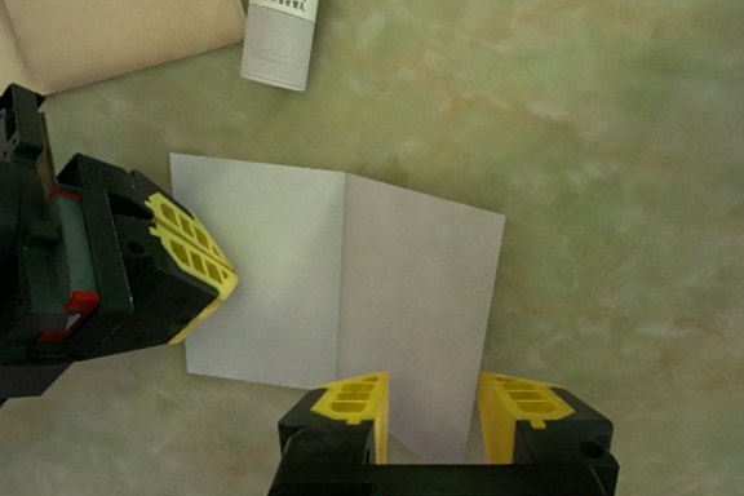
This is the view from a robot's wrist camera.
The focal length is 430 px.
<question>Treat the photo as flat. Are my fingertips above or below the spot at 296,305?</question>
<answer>Below.</answer>
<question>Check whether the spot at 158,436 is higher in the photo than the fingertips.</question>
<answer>No.</answer>
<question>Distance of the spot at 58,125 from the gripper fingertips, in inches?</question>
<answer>Approx. 8 in.</answer>
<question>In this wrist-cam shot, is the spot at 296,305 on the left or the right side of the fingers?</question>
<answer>Left.</answer>
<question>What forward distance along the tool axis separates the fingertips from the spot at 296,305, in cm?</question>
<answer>Approx. 5 cm.</answer>
